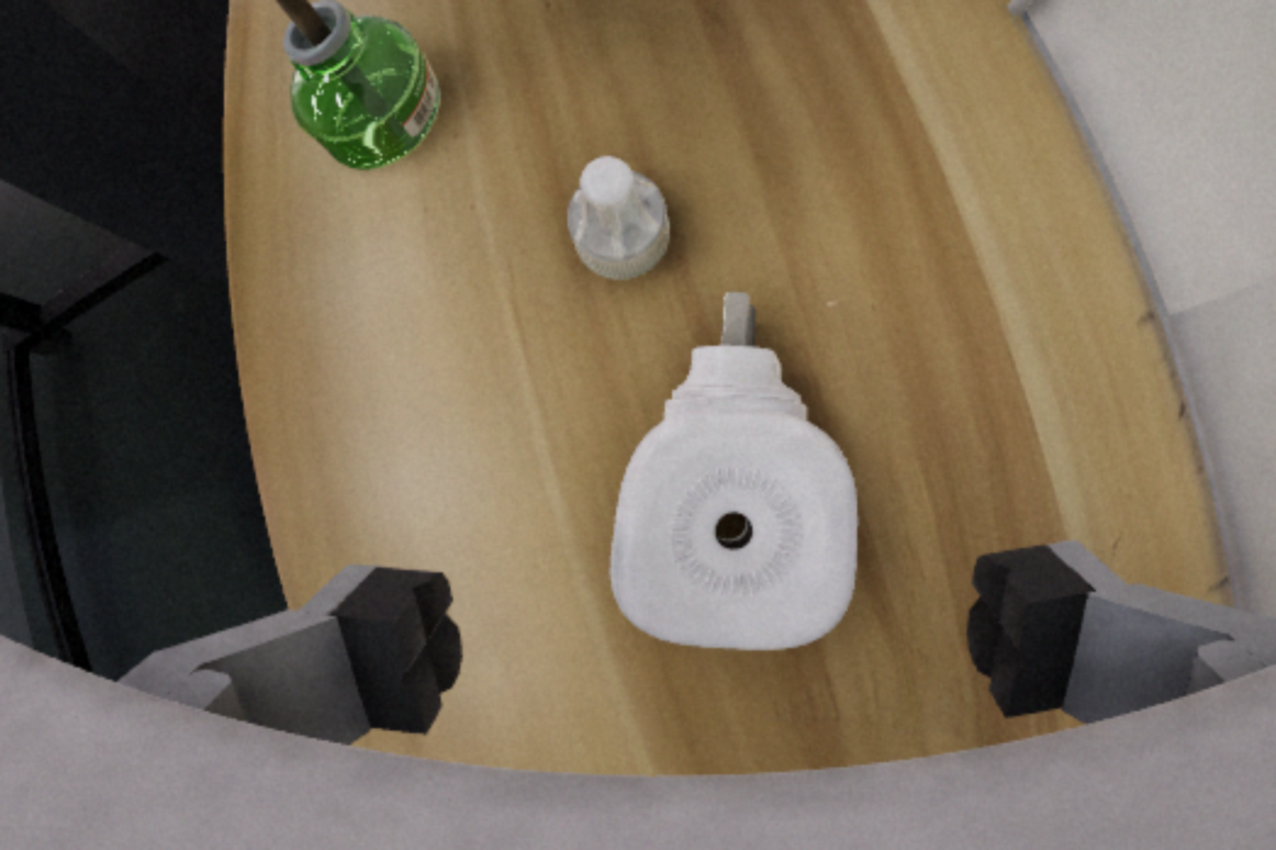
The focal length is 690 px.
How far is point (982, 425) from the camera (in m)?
0.19
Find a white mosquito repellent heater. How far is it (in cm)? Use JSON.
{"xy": [792, 585], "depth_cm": 14.5}
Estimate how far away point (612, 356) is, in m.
0.20
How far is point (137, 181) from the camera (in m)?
0.34
